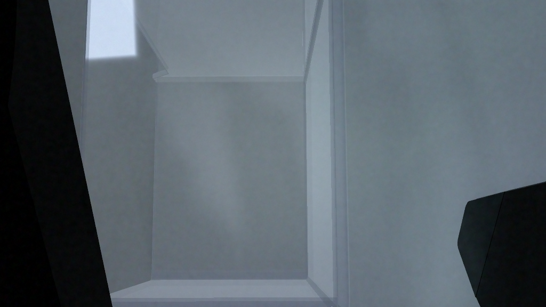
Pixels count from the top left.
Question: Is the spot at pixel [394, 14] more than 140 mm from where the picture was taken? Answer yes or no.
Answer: yes

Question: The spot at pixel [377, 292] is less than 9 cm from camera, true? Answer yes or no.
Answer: no

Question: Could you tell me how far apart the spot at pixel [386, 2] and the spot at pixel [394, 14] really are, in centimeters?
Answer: 0.5 cm

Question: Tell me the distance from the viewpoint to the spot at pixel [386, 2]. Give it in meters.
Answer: 0.218 m

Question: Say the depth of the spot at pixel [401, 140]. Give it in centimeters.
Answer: 21.1 cm

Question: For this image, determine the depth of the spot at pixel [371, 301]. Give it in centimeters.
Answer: 20.3 cm

